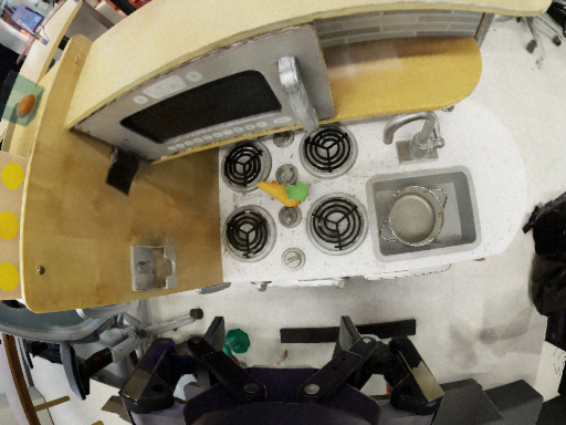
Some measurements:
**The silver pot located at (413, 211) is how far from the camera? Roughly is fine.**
About 0.56 meters.

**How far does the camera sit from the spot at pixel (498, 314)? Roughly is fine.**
About 0.82 meters.

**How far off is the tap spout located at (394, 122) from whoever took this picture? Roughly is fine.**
About 0.36 meters.

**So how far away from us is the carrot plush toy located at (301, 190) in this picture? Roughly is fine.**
About 0.53 meters.

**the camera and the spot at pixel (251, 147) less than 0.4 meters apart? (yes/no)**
No.

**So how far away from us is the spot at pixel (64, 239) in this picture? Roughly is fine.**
About 0.23 meters.

